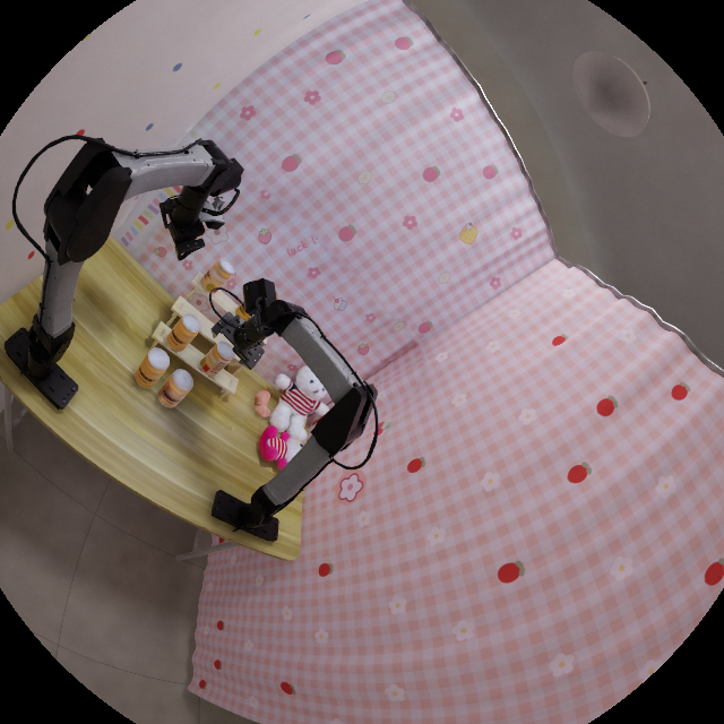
### Does the orange jar at (225, 353) fall at a range of less than 1000 mm from the camera?
yes

### Does point (510, 94) fall at a range of less than 2000 mm from the camera?
yes

### Does point (147, 177) fall at a range of less than 500 mm from the camera?
yes

### Does point (310, 346) fall at a range of less than 1000 mm from the camera?
yes

### Does point (515, 151) fall at a range of less than 1300 mm from the camera?
yes

### Does point (531, 125) fall at a range of less than 500 mm from the camera?
no

